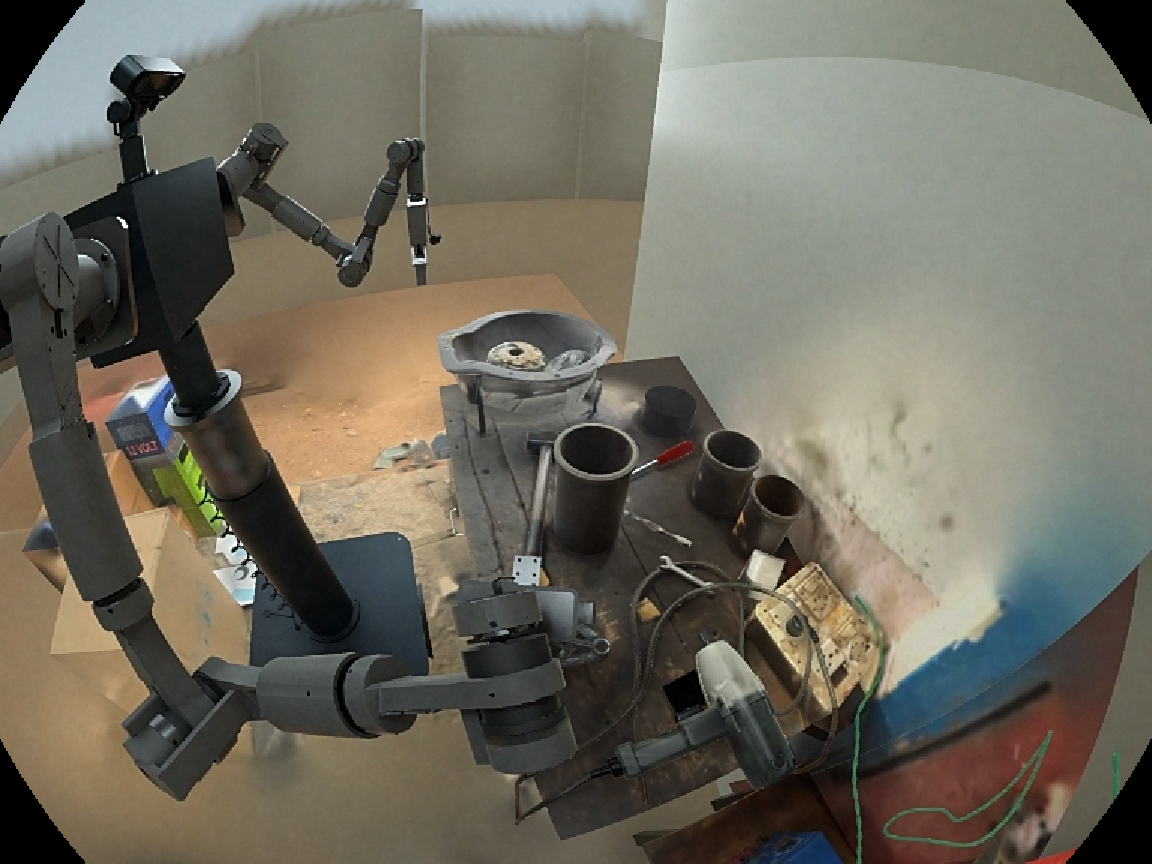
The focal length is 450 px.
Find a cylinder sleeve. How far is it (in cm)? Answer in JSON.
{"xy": [600, 488], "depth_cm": 61.1}
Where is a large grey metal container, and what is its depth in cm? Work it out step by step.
Pixel: (561, 393)
Endpoints: (459, 385), (607, 333)
Size in pixels = sqrt((607 - 459)^2 + (385 - 333)^2) = 157 px
Actual size: about 32.2 cm
Distance from the camera = focal length * actual size / size in pixels = 450 * 32.2 / 157 = 92.3 cm
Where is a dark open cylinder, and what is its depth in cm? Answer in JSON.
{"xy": [782, 500], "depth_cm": 72.6}
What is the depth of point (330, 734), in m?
0.20
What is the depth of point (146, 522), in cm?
83.5
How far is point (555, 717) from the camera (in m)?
0.19
